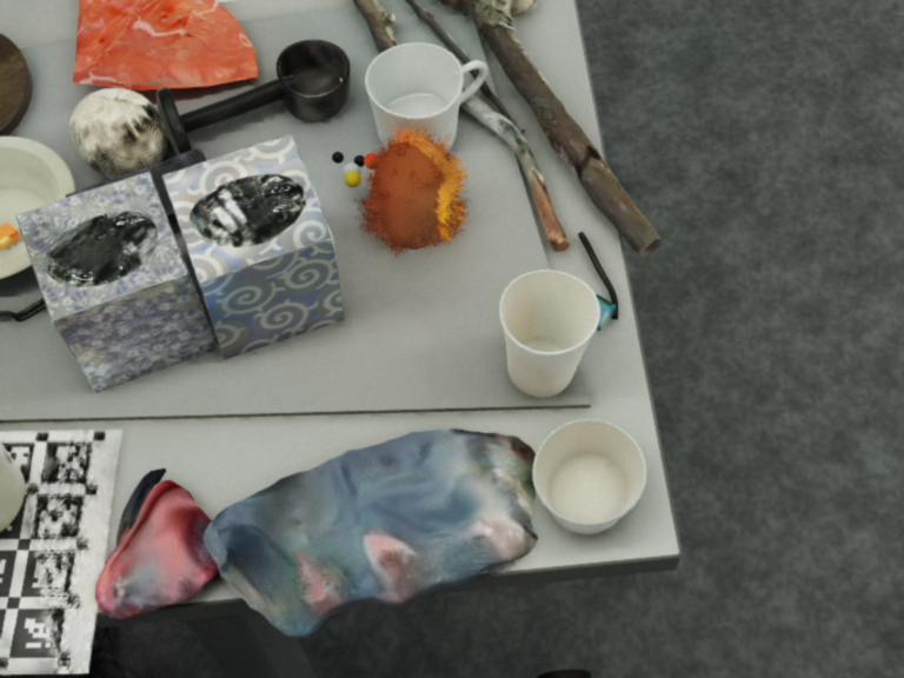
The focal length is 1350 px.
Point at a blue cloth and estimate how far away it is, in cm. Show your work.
Position in the image: (271, 537)
Edges: (351, 449), (407, 601)
Span in the image = √((407 − 351)² + (601 − 449)²) = 162 px
Actual span ≈ 13.2 cm
Depth = focal length × actual span / span in the image = 1350 × 13.2 / 162 = 110.0 cm
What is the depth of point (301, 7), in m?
1.362
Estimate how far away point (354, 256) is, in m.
1.205
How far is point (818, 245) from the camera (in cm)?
206.9
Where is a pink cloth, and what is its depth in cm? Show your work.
Position in the image: (168, 527)
Edges: (142, 615), (189, 492)
Span in the image = √((189 − 142)² + (615 − 492)²) = 132 px
Actual span ≈ 10.5 cm
Depth = focal length × actual span / span in the image = 1350 × 10.5 / 132 = 107.4 cm
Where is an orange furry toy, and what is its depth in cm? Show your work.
Position in the image: (407, 199)
Edges: (396, 131), (420, 248)
Span in the image = √((420 − 396)² + (248 − 131)²) = 119 px
Actual span ≈ 10.4 cm
Depth = focal length × actual span / span in the image = 1350 × 10.4 / 119 = 118.0 cm
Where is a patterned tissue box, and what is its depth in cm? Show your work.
Position in the image: (113, 284)
Edges: (83, 192), (149, 374)
Span in the image = √((149 − 83)² + (374 − 192)²) = 194 px
Actual span ≈ 16.5 cm
Depth = focal length × actual span / span in the image = 1350 × 16.5 / 194 = 114.8 cm
